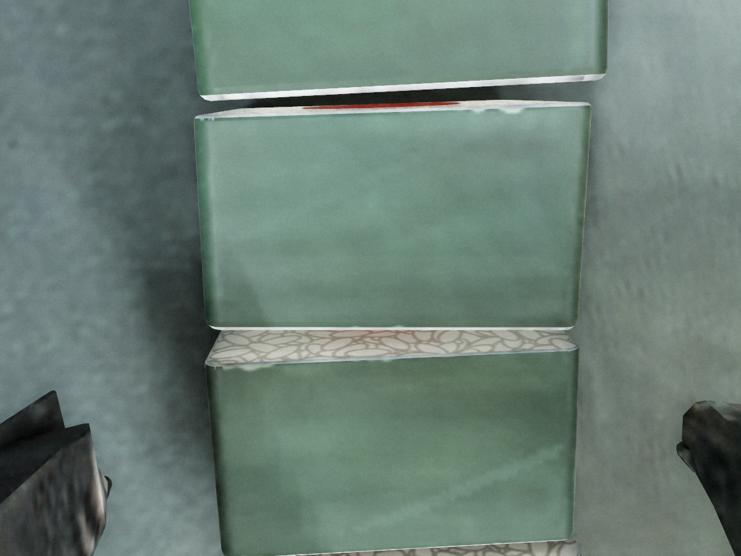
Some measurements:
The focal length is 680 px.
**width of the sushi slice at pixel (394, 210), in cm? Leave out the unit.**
2.1

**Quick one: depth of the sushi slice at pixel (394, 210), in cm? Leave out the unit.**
6.3

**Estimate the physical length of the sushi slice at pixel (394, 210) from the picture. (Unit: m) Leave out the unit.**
0.036

